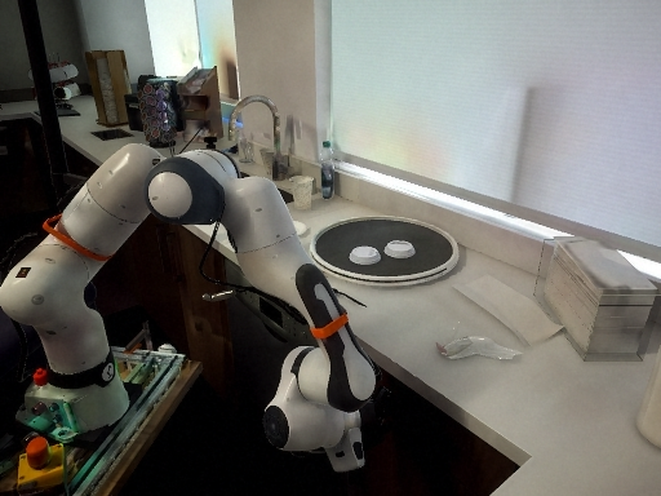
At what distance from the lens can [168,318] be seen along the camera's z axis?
7.893ft

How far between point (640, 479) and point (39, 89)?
1451 millimetres

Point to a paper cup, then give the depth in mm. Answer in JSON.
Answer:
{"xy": [298, 194], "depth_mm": 1873}

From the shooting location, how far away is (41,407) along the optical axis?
0.995 metres

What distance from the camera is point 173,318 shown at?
2.336m

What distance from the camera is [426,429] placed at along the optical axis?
1.074 meters

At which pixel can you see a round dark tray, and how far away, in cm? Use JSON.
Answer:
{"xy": [429, 249], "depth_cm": 152.1}

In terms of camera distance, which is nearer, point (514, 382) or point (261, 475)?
point (514, 382)

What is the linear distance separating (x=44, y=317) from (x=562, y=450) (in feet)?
2.959

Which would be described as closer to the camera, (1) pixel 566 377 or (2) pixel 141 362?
(1) pixel 566 377

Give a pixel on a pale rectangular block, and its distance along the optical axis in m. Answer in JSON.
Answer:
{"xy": [620, 274], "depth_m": 1.069}

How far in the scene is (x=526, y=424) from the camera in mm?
914

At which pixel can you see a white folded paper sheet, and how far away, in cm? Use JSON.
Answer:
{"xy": [482, 292], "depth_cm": 133.6}

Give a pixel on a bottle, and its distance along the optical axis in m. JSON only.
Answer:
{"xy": [329, 181], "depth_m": 1.972}

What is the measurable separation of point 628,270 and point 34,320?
1.164 m

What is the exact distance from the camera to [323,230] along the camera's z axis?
1647 millimetres

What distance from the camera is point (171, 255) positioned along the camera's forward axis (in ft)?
6.577

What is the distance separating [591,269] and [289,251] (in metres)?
0.696

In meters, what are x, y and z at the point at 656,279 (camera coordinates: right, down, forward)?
(0.772, 0.075, 1.185)

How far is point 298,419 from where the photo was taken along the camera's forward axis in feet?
2.738

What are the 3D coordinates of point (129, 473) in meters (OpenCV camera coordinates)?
(-0.416, 0.467, 1.038)

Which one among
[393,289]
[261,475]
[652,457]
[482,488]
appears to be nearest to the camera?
[652,457]
